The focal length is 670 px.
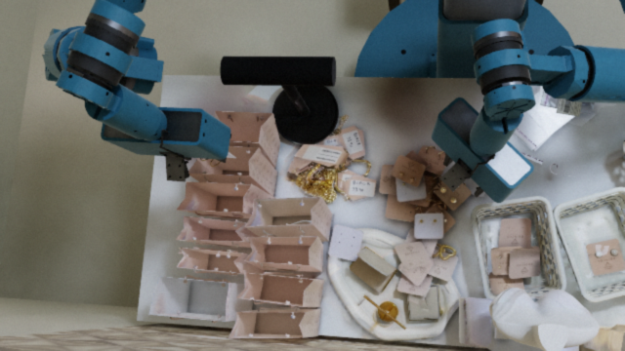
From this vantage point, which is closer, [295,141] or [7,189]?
[295,141]

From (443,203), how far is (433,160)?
75 mm

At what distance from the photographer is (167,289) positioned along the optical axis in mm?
1075

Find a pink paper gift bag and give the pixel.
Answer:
(305, 258)

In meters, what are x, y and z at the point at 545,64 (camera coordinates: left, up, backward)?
(-0.269, 0.128, -0.774)

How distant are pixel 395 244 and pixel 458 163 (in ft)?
0.723

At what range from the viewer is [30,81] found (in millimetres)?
2175

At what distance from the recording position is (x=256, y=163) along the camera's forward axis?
1.071 meters

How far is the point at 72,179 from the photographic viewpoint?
6.845ft

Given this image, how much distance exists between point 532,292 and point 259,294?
443mm

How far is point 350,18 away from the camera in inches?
79.97

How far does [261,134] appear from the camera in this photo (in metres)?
1.055

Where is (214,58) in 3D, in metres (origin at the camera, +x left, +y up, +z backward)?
(0.304, 0.362, -2.081)

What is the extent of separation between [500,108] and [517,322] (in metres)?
0.263

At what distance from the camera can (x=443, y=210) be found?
112.3cm

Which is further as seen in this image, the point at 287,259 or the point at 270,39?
the point at 270,39

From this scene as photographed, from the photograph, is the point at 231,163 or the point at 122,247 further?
the point at 122,247

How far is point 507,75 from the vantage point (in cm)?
74.5
